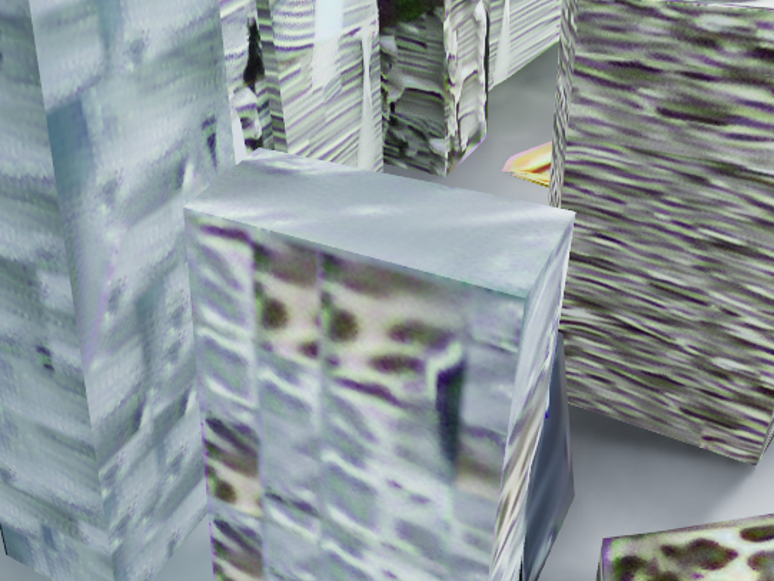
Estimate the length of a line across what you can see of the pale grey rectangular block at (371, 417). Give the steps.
Real size ≈ 13.7 cm
Opposite edges: (197, 390), (540, 444)
Apparent size = √((540 - 197)² + (444 - 390)²) = 347 px
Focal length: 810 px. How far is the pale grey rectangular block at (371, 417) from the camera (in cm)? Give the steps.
Depth = focal length · real size / apparent size = 810 · 13.7 / 347 = 32.0 cm
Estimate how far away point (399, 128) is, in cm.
70.7
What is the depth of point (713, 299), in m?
0.379
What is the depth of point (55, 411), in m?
0.330
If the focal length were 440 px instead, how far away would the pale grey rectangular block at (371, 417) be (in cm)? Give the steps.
Depth = focal length · real size / apparent size = 440 · 13.7 / 347 = 17.4 cm
